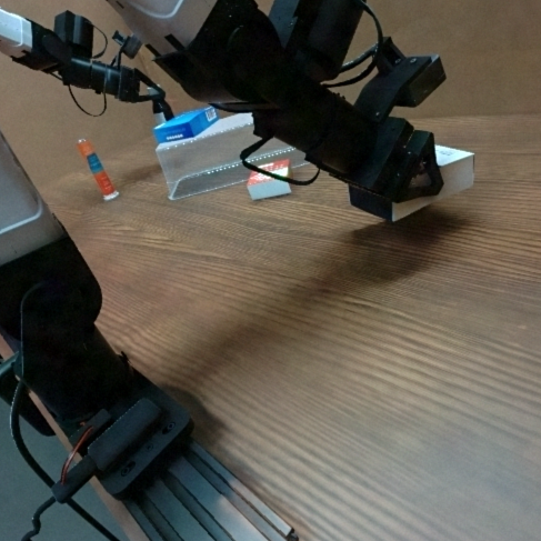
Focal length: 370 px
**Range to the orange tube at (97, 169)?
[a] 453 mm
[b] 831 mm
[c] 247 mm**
b

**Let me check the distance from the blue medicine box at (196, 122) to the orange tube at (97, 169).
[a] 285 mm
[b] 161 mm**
a

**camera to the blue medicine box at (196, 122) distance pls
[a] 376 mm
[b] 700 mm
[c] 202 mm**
b

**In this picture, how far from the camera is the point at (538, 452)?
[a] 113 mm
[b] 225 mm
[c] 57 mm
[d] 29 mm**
b

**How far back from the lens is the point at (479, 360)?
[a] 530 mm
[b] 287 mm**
b

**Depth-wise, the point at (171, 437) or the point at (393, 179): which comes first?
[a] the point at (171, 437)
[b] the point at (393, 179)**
a

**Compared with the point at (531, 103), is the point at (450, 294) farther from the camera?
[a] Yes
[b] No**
b

